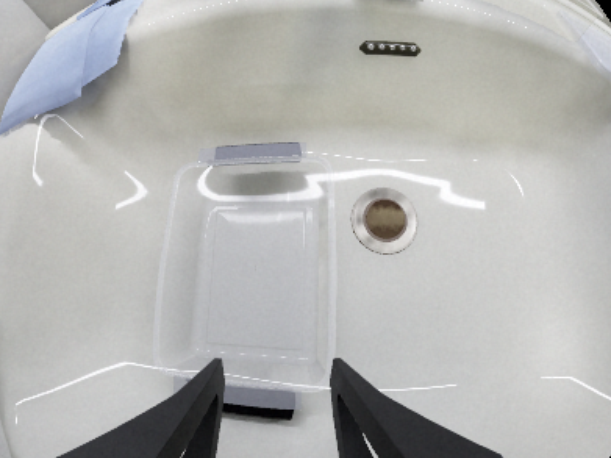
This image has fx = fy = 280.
<question>Determine whether the folded blue towel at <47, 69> or the clear container at <289, 311> is closer to the gripper's fingertip.</question>
<answer>clear container</answer>
<question>Determine whether point <535, 208> or point <405, 255> is closer to the gripper's fingertip.</question>
<answer>point <405, 255></answer>
